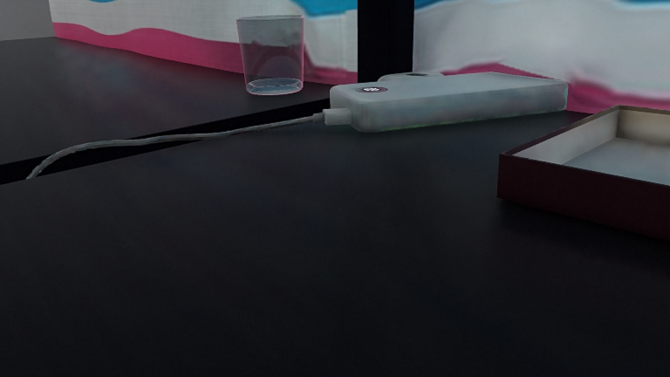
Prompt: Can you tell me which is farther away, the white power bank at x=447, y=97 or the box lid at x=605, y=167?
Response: the white power bank

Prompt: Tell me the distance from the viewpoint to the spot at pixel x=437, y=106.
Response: 0.366 m

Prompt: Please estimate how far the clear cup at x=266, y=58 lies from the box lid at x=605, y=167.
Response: 0.323 m

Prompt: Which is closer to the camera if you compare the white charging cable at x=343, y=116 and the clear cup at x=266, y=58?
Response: the white charging cable

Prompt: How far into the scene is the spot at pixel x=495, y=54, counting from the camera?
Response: 0.440 m

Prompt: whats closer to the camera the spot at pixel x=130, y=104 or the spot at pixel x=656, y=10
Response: the spot at pixel x=656, y=10

